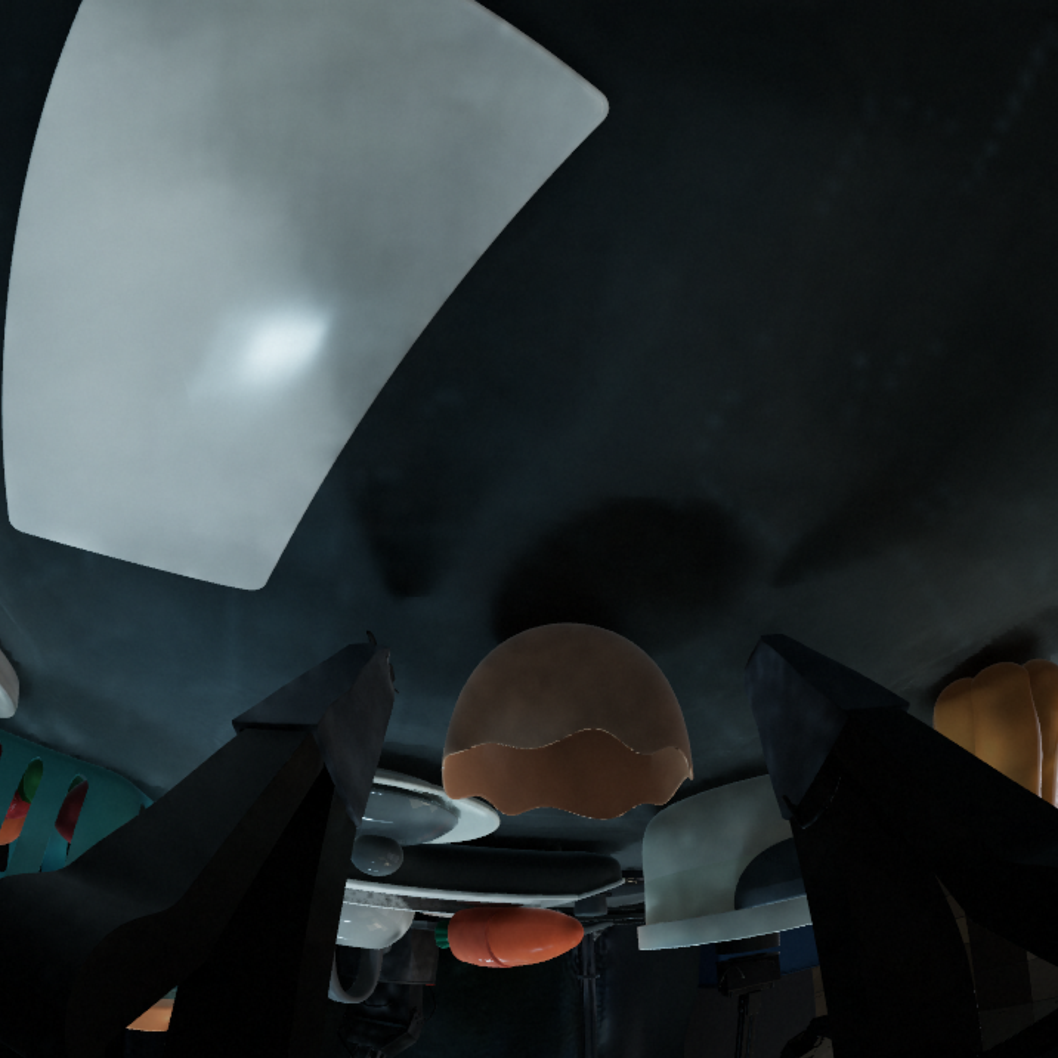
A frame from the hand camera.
**Question:** Using depth, how far is the cleaver at (293, 145) from the brown rounded toy at (587, 754), in inches? Roughly is fine. Answer in a sentence.
**Answer:** They're about 4 inches apart.

**Question:** Given the brown rounded toy at (587, 754) and the cleaver, return the one farther from the camera. Answer in a sentence.
**Answer:** The farther one is the brown rounded toy.

**Question:** Is the breadth of the brown rounded toy at (587, 754) smaller than 3 inches?
**Answer:** yes

**Question:** How far from the camera would you say the orange carrot at (466, 924) is, in inches? Roughly is fine. Answer in a sentence.
**Answer:** It's about 9 inches away.

